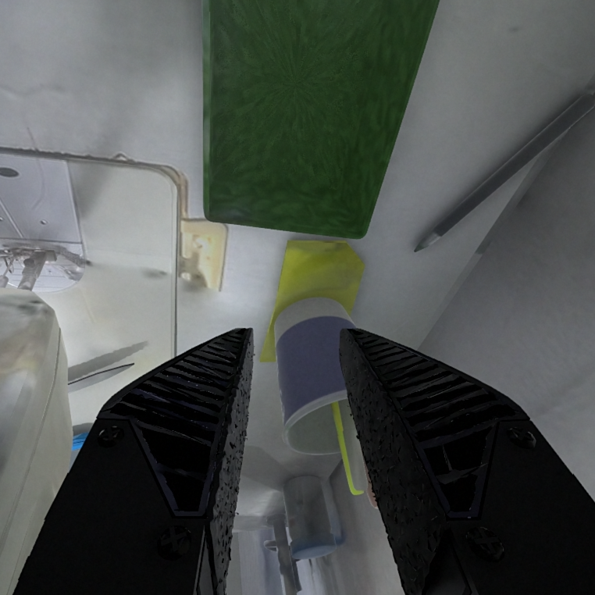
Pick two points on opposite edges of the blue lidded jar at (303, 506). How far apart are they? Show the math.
Actual span ≈ 5.8 cm
Edge pixels: (285, 510), (325, 502)
Span in pixels = √((325 − 285)² + (510 − 502)²) = 41 px
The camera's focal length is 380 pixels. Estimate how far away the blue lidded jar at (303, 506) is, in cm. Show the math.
Depth = focal length × actual span ÷ span in pixels = 380 × 5.8 ÷ 41 = 53.8 cm
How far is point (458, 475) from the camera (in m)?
0.062
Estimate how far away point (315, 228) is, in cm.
21.4
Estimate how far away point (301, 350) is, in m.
0.256
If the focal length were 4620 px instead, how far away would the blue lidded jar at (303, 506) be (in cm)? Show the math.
Depth = focal length × actual span ÷ span in pixels = 4620 × 5.8 ÷ 41 = 653.6 cm
